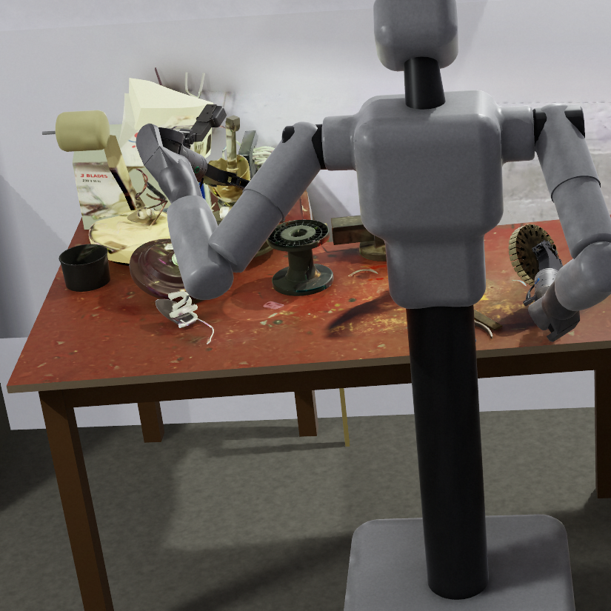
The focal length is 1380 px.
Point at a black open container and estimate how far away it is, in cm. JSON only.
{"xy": [82, 264], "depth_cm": 325.2}
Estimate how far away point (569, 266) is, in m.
2.37
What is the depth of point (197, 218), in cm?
244.6
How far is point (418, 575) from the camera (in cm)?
294.4
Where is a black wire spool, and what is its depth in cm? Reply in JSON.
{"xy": [290, 238], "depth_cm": 306.2}
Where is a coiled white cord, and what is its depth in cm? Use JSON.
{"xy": [177, 317], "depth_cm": 296.7}
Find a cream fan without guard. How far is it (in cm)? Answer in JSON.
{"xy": [124, 228], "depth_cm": 327.2}
